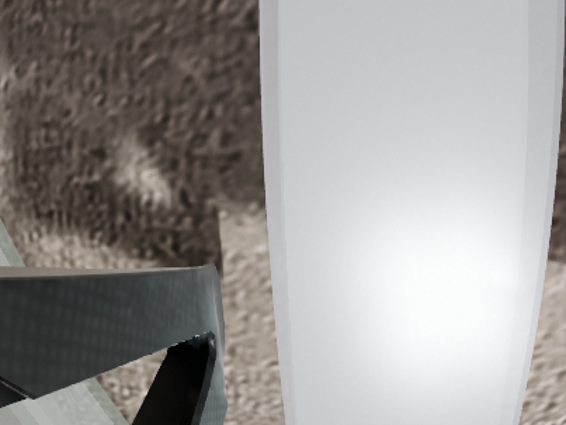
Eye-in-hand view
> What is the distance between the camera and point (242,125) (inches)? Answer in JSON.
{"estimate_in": 3.4}
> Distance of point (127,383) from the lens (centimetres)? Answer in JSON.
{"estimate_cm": 10.5}
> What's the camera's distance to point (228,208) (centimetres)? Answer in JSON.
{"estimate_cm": 9.0}
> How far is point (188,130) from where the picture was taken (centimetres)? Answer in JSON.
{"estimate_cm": 8.7}
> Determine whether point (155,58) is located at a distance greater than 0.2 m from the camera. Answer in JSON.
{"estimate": false}
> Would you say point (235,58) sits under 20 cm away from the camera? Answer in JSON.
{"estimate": true}
